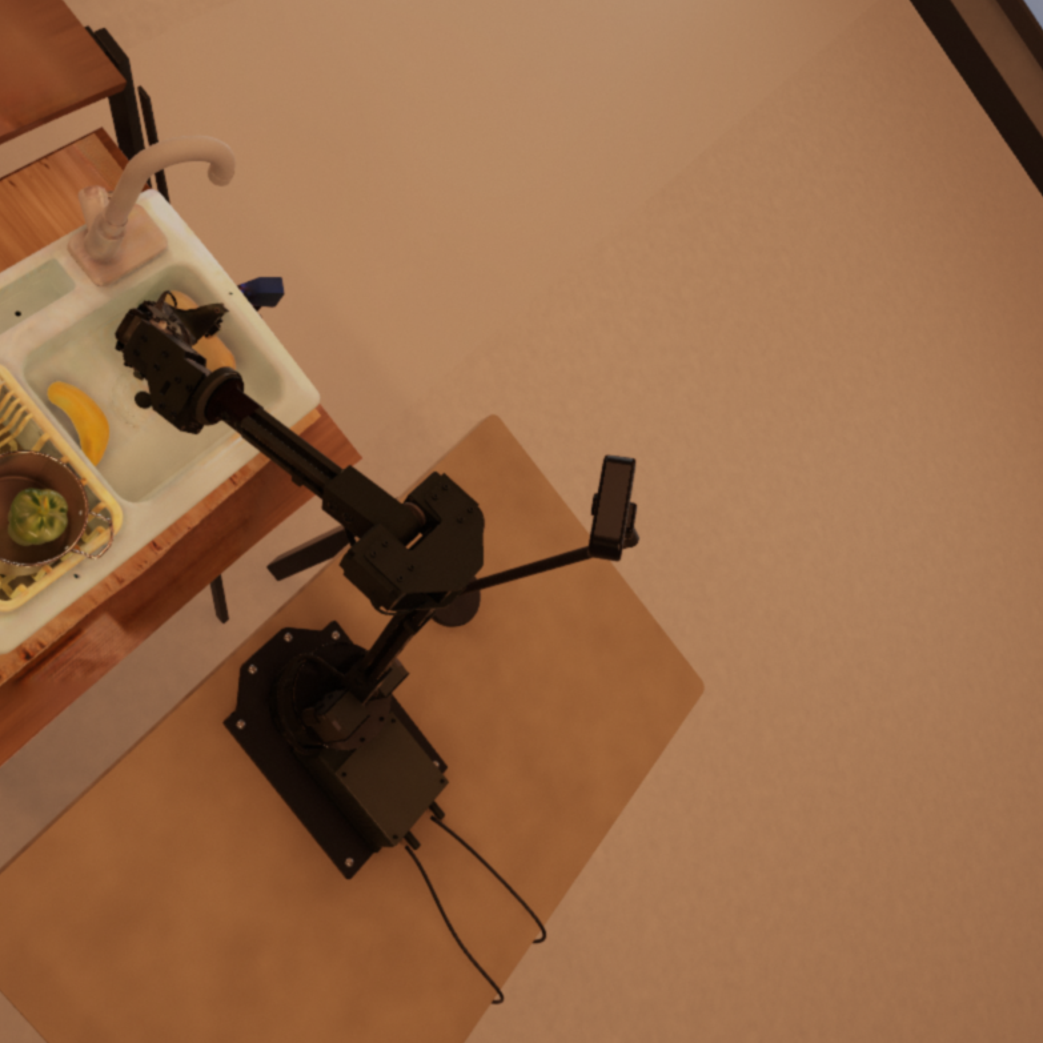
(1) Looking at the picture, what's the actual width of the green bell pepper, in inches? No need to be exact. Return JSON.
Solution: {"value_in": 2}
